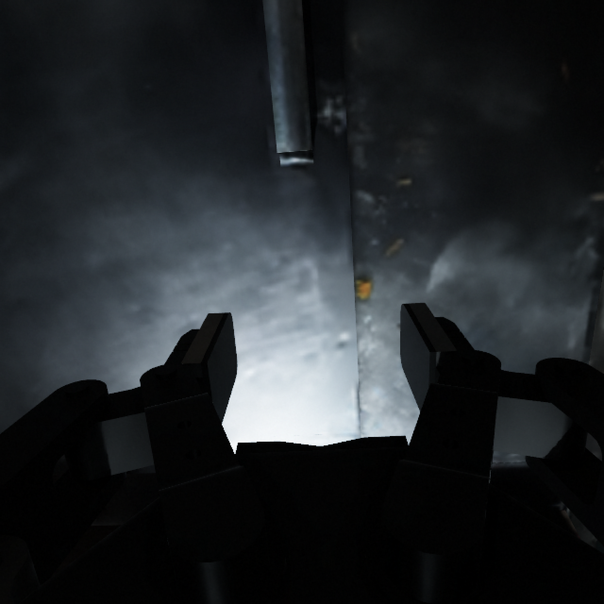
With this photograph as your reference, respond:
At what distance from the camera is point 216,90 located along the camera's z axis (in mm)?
286

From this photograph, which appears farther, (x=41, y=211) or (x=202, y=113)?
(x=41, y=211)

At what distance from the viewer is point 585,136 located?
291 mm

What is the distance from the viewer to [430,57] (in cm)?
27.9

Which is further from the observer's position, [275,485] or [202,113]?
[202,113]

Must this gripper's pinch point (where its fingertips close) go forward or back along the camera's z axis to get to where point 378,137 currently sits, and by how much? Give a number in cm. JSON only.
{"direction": "forward", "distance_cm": 14.0}

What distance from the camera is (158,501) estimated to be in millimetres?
78

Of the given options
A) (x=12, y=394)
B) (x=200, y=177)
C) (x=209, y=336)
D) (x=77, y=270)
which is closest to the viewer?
(x=209, y=336)

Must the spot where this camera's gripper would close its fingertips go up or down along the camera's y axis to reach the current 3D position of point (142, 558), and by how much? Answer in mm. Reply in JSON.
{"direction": "down", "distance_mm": 23}

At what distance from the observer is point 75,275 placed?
1.083 feet

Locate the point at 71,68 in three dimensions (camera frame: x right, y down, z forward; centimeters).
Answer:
(-13.3, -13.4, 28.5)

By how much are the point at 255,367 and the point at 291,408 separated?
0.137ft

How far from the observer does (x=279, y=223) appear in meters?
0.31

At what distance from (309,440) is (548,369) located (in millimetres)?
284

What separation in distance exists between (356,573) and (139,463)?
66 mm

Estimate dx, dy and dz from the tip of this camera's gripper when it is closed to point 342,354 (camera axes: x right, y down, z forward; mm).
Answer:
(23, 24, 189)

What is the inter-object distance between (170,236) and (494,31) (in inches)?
8.81

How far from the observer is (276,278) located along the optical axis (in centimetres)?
32.7

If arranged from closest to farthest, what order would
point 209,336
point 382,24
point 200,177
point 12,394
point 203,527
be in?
point 203,527 → point 209,336 → point 382,24 → point 200,177 → point 12,394

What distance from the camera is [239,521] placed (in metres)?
0.06

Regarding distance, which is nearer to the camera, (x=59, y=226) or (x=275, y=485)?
(x=275, y=485)

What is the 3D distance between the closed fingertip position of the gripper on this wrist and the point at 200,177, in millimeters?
186

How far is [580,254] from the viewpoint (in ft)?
1.04

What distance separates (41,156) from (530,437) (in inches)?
12.19

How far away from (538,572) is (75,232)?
0.32 m

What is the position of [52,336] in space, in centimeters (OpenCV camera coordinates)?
(-17.5, 2.4, 34.7)

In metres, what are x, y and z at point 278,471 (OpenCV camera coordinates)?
(-0.004, 0.028, 0.082)
